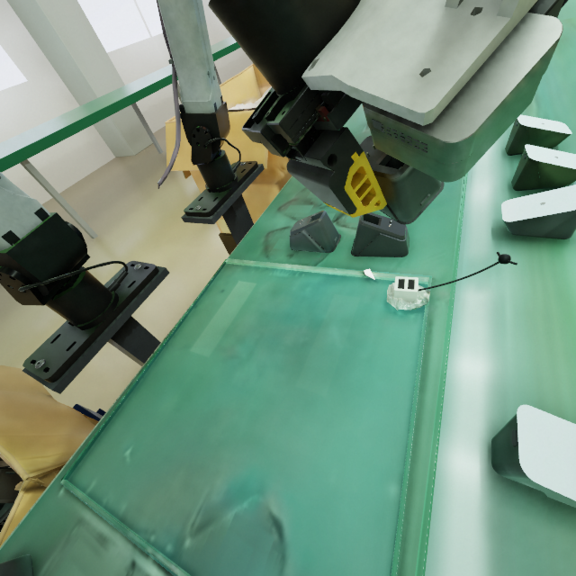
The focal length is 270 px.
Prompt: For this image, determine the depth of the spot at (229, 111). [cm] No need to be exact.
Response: About 66 cm

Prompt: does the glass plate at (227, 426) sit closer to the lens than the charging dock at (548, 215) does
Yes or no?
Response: Yes

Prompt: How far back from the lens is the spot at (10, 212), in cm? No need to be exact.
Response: About 26 cm

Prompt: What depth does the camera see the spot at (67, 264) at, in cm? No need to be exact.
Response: About 31 cm

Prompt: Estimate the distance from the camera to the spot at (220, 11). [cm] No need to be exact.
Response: About 12 cm

